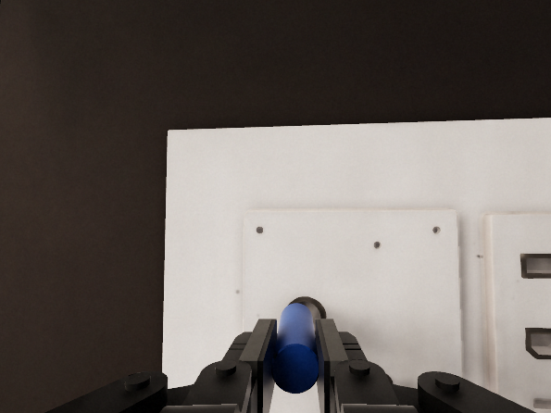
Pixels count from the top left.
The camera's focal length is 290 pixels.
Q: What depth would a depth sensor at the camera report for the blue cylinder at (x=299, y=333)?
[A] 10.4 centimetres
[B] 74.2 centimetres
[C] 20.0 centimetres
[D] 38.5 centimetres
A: A
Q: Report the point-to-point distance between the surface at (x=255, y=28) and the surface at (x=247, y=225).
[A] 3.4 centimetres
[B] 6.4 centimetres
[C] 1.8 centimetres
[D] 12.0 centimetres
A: D
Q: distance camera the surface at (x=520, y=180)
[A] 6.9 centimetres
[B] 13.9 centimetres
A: B
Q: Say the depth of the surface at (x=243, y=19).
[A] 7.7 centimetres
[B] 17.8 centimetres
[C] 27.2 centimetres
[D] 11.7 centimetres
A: B
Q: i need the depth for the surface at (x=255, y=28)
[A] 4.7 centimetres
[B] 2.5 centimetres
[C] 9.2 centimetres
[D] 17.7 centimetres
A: D
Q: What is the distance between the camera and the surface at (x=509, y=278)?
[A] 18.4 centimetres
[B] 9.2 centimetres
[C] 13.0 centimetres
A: C
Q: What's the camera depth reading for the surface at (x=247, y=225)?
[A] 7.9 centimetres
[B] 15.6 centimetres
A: B
